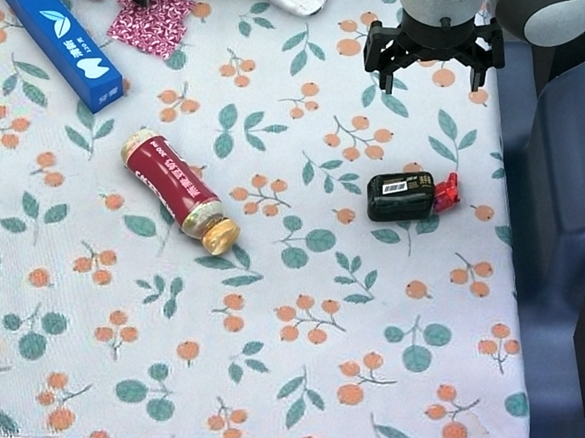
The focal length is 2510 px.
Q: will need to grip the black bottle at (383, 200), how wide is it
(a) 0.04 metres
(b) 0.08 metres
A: (b) 0.08 metres
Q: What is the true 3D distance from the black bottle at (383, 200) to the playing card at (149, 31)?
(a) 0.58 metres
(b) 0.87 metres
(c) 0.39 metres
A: (c) 0.39 metres
